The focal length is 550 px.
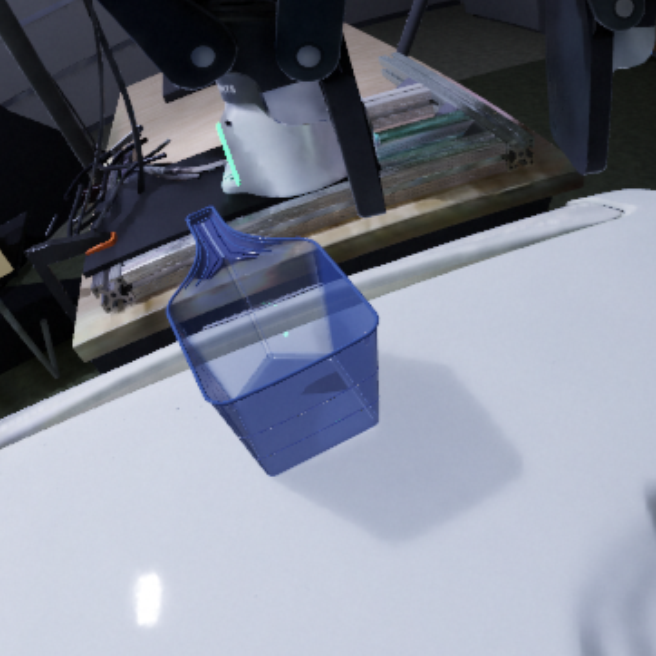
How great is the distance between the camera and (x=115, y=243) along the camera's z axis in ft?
1.923

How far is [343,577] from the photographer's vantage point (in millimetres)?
183

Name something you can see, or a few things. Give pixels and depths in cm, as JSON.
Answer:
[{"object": "blue scoop", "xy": [316, 341], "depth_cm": 26.0}]

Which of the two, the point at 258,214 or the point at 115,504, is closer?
the point at 115,504

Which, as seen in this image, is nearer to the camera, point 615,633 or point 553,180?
point 615,633

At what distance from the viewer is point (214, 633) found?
175 mm

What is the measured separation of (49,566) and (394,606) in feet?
0.506

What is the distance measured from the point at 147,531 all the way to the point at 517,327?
0.193 meters

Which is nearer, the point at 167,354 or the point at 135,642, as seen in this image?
the point at 135,642

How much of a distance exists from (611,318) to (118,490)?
248 mm

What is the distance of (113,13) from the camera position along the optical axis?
8.2 centimetres

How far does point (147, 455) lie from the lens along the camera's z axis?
0.243 metres

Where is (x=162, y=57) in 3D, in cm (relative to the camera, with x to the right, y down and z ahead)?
(-2.9, -5.0, 9.0)

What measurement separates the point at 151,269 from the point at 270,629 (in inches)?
17.71

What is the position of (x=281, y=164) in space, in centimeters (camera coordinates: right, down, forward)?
(-4.6, -16.9, 54.8)

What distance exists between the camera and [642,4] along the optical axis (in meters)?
0.085

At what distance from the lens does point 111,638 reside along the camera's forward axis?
0.587 ft

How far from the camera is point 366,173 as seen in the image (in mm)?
117
